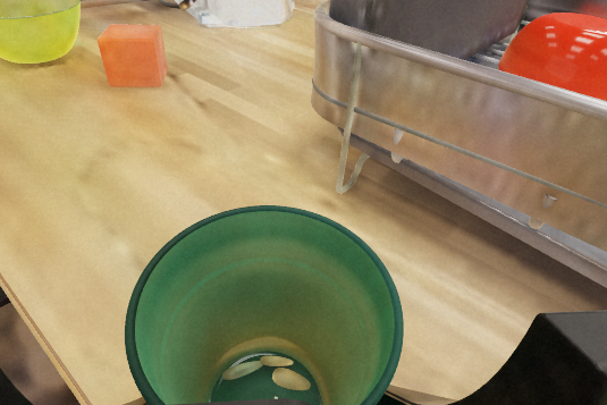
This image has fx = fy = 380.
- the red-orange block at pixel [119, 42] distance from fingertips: 35.5 cm.
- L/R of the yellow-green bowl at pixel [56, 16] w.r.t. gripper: Left.
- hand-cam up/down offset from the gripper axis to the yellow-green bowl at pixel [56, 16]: 13.5 cm up.
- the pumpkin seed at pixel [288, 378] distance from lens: 16.7 cm.
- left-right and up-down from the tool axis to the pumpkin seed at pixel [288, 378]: 1.1 cm right / 1.4 cm down.
